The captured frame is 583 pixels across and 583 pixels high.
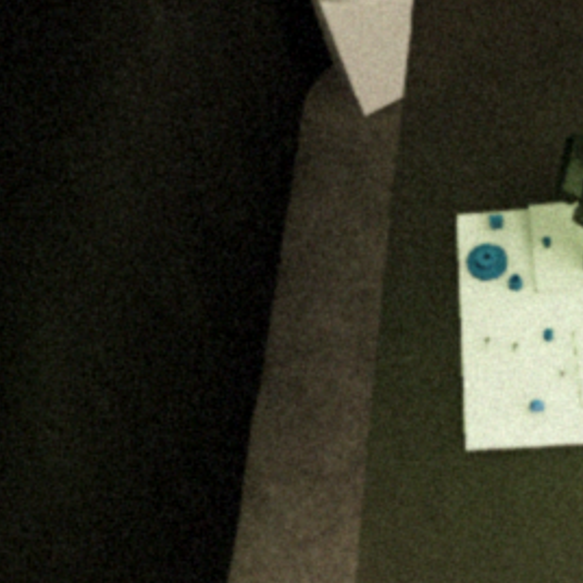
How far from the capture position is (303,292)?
8.175 feet

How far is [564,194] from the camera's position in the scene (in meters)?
1.13

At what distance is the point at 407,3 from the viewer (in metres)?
2.53

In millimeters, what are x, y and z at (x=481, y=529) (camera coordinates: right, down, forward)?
(247, 308, 1228)

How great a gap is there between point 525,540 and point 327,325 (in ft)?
4.13

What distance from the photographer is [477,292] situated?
4.568ft

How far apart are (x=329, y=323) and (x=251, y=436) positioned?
340 millimetres

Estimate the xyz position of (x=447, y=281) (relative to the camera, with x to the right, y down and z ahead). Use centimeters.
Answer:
(23.5, -1.5, 142.2)

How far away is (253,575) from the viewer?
2.16 meters

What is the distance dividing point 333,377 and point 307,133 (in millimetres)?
783

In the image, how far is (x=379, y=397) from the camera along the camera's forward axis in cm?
135.7

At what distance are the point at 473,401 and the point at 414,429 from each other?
9.0 cm

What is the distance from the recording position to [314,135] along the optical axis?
2.75 metres

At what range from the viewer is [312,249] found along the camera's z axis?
255.3 centimetres

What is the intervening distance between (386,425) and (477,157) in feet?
1.56

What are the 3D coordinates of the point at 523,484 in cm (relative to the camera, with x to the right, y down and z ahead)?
(30.6, 25.4, 124.3)

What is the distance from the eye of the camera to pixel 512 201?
4.802 ft

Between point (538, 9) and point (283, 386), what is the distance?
3.697ft
